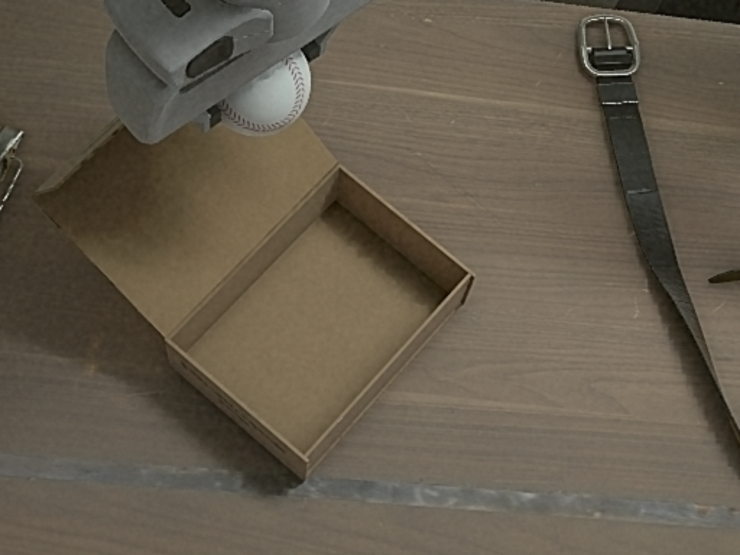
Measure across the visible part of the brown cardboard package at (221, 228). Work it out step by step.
Physical size ≈ 29.2 cm
Edge pixels: (107, 125), (392, 382)
Apparent size = sqrt((392 - 107)^2 + (382 - 125)^2) = 384 px
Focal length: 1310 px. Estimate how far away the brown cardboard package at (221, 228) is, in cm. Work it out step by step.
Depth = focal length * physical size / apparent size = 1310 * 29.2 / 384 = 99.6 cm
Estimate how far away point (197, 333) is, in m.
1.06
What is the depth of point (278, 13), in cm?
72.1
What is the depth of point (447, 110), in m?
1.17
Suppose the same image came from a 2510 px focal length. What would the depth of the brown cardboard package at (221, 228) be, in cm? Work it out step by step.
Depth = focal length * physical size / apparent size = 2510 * 29.2 / 384 = 190.9 cm
